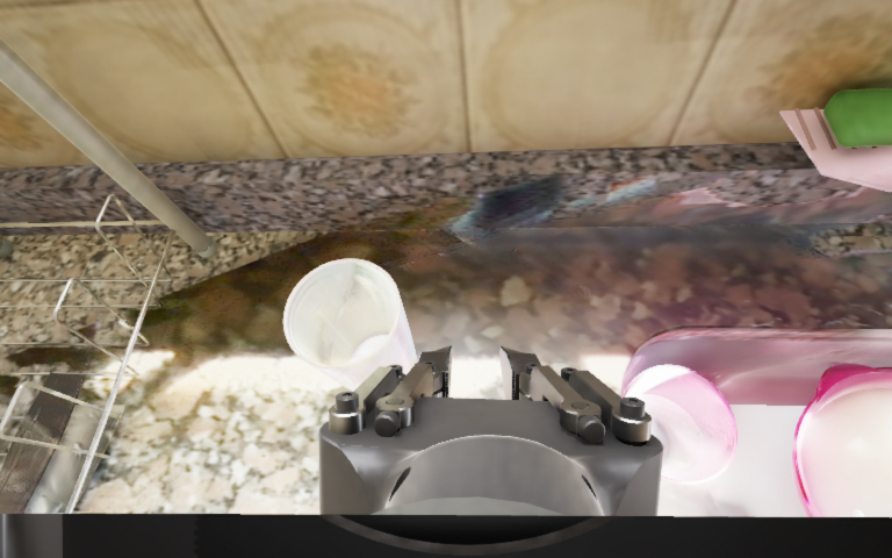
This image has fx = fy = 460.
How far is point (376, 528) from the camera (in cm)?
1.6
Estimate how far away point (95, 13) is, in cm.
27.6
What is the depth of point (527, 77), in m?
0.301
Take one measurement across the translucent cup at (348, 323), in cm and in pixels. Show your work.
Physical size: about 6.7 cm
Edges: (288, 344), (402, 306)
Size in the image = sqrt((402 - 288)^2 + (344 - 306)^2) = 120 px
